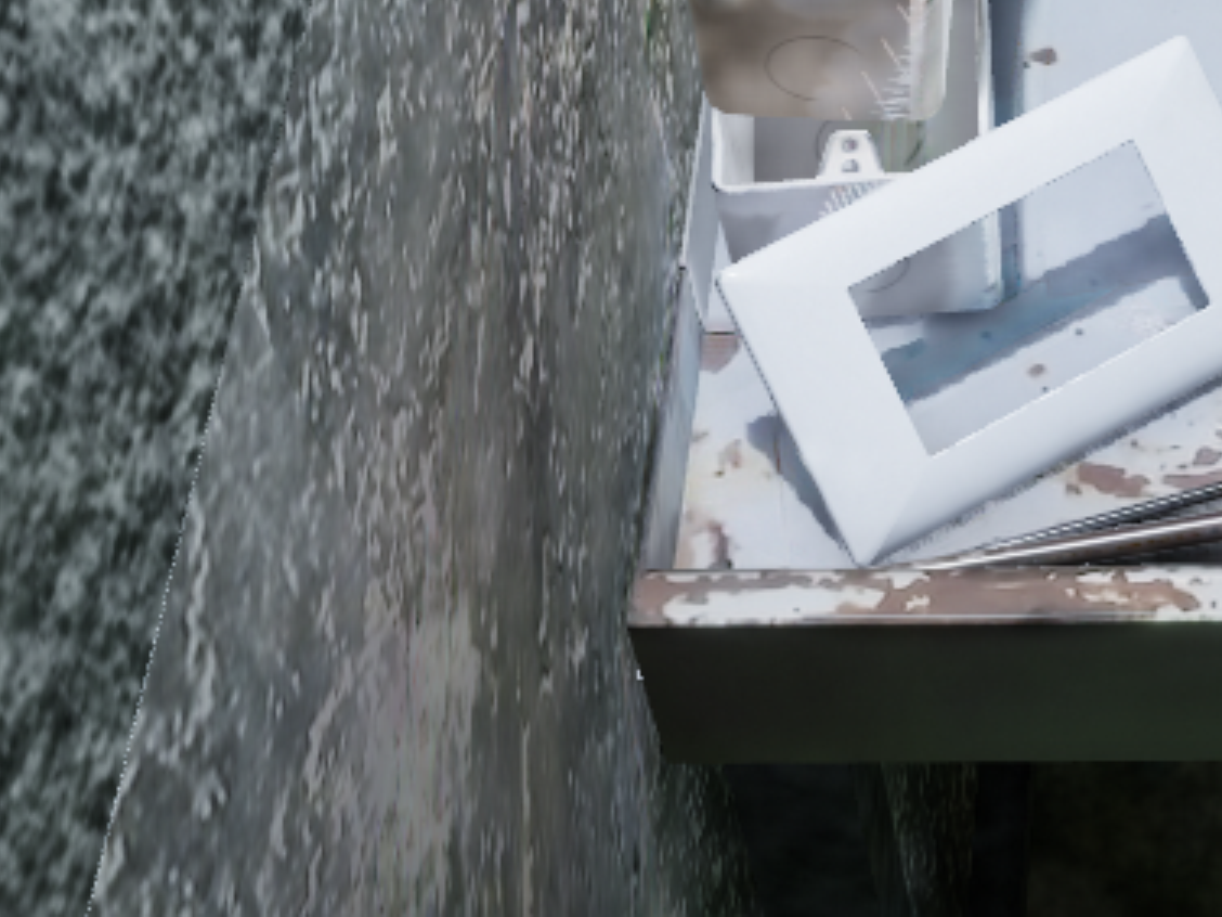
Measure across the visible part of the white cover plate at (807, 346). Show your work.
Actual span ≈ 7.1 cm
Opposite edges: (945, 154), (1095, 444)
Span in the image = √((1095 - 945)² + (444 - 154)²) = 326 px
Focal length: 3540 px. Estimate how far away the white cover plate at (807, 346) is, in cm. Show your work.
Distance from the camera = focal length × actual span / span in the image = 3540 × 7.1 / 326 = 77.1 cm
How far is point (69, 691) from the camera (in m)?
0.421
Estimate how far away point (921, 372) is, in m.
0.786
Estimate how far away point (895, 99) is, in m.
0.768
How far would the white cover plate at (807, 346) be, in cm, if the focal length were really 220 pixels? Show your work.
Distance from the camera = focal length × actual span / span in the image = 220 × 7.1 / 326 = 4.8 cm
